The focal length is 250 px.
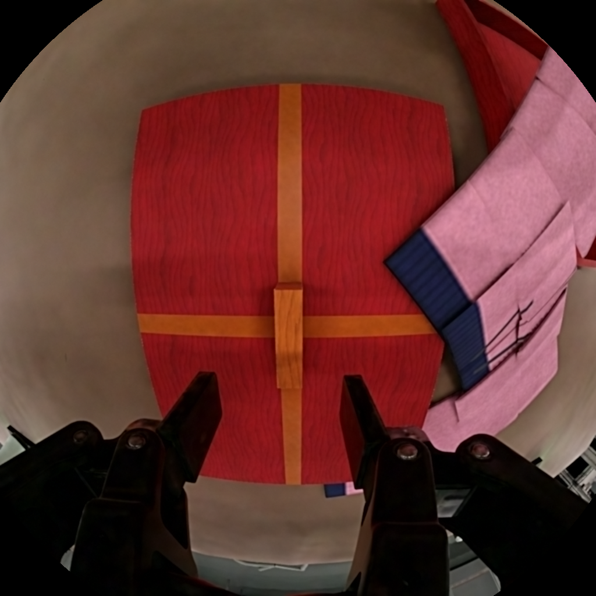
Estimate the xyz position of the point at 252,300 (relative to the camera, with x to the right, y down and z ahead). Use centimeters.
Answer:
(-2.8, 0.2, 14.7)

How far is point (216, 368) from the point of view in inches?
6.19

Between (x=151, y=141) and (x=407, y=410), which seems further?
(x=407, y=410)

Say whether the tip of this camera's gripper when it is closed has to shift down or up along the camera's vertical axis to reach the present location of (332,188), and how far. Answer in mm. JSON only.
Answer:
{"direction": "up", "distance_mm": 101}

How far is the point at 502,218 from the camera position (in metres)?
0.120

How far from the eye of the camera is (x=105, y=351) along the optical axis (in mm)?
181

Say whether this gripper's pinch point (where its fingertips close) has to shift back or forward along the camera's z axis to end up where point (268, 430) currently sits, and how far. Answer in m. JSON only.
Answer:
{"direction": "forward", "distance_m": 0.077}

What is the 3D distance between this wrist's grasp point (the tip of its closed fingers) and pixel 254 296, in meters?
0.070

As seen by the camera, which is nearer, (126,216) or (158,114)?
(158,114)

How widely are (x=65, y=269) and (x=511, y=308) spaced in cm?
40.1

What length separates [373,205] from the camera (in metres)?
0.135

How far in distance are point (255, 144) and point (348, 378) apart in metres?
0.136

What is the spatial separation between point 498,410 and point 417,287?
0.678 ft

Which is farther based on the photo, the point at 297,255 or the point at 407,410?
the point at 407,410

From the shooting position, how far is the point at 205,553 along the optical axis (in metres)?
0.288

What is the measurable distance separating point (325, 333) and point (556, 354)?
0.310 m

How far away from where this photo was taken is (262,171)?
0.131 metres

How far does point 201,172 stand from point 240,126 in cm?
3.9

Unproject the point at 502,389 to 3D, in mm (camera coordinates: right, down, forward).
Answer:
(212, 94, 180)

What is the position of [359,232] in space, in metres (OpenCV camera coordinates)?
(0.037, -0.039, 0.138)

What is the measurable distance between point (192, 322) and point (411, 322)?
0.474ft

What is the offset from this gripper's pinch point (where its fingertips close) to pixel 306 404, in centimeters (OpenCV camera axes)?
(1.3, 3.8, 7.1)

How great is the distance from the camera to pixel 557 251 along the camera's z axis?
0.376 feet

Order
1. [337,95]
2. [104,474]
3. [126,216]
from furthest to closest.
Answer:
[126,216] > [337,95] > [104,474]

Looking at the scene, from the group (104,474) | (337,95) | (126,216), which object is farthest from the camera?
(126,216)

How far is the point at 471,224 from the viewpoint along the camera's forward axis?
0.125 meters

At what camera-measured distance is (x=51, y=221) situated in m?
0.151
